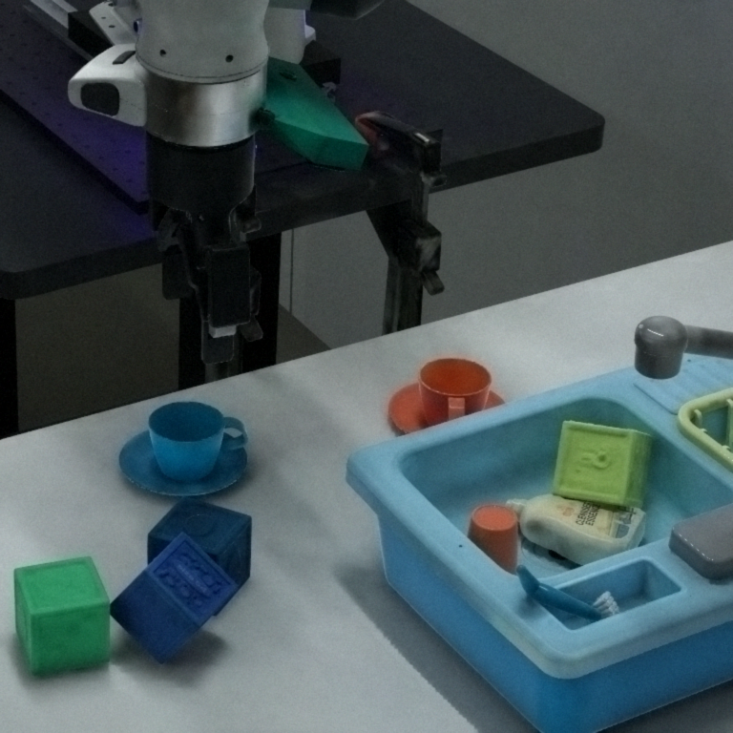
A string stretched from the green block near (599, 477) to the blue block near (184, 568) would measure 0.30 metres.
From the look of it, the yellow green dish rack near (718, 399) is 1.61 metres from the camera.
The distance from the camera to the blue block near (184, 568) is 1.47 metres.
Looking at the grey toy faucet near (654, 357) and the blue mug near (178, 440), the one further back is the blue mug.
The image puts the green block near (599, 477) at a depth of 1.56 metres.
